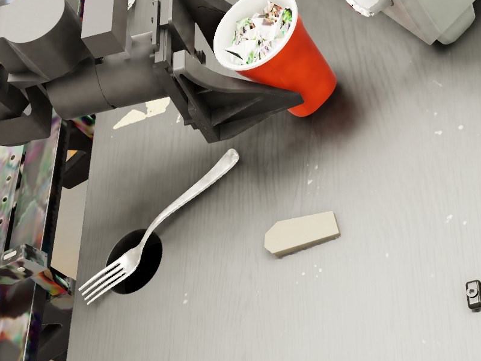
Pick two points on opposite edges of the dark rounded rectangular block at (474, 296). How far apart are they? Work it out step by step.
Actual size ~ 2.0 cm
Edges: (472, 280), (476, 308)
Size in the image = sqrt((476 - 472)**2 + (308 - 280)**2) = 28 px
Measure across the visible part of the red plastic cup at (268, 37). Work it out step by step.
Actual size ~ 11.1 cm
Edges: (228, 10), (336, 84)
Size in the image = sqrt((336 - 228)**2 + (84 - 10)**2) = 131 px
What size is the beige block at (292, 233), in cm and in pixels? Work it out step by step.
Actual size ~ 6.5 cm
Edges: (264, 243), (336, 219)
Size in the image = sqrt((336 - 264)**2 + (243 - 219)**2) = 76 px
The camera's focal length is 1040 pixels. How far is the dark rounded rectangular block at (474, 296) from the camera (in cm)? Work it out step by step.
Depth = focal length * actual size / size in the image = 1040 * 2.0 / 28 = 74.3 cm
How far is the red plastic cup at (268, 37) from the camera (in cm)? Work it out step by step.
Depth = focal length * actual size / size in the image = 1040 * 11.1 / 131 = 88.1 cm
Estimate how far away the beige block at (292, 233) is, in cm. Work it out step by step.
Depth = focal length * actual size / size in the image = 1040 * 6.5 / 76 = 88.9 cm
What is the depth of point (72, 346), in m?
0.916
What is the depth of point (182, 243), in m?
0.908
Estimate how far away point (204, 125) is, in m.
0.853
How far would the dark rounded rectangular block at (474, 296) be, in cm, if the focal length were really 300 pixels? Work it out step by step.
Depth = focal length * actual size / size in the image = 300 * 2.0 / 28 = 21.4 cm
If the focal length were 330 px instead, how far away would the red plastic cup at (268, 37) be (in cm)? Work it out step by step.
Depth = focal length * actual size / size in the image = 330 * 11.1 / 131 = 28.0 cm
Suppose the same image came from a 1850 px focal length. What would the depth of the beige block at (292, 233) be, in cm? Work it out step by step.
Depth = focal length * actual size / size in the image = 1850 * 6.5 / 76 = 158.2 cm
